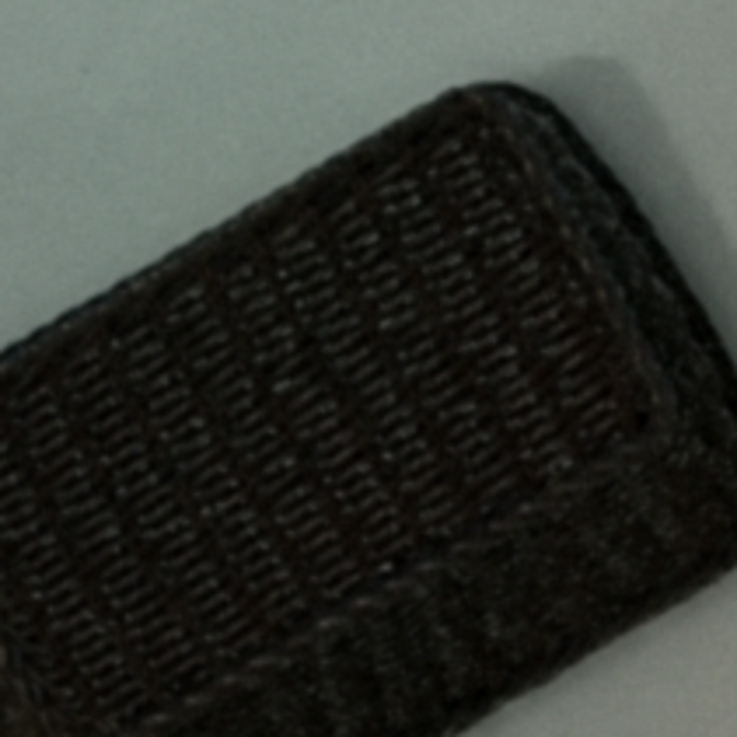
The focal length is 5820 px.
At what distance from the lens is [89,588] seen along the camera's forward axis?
6.364ft

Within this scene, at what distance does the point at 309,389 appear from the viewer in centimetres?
195.9

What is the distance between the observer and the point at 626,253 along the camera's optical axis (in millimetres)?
2011

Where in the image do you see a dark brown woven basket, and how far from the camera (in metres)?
(371,696), 1.980 metres

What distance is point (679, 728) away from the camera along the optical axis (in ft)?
6.629

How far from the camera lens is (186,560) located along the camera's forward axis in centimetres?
194.5

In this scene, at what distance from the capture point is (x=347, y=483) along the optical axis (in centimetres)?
195.0

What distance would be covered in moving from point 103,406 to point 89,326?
0.028 m

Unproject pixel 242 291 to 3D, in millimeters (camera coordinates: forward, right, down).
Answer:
(1967, -42, -26)

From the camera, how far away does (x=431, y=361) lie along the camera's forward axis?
1961 millimetres

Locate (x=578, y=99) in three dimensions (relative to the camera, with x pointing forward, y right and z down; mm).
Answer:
(2077, 75, -96)

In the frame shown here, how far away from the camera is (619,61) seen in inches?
81.89
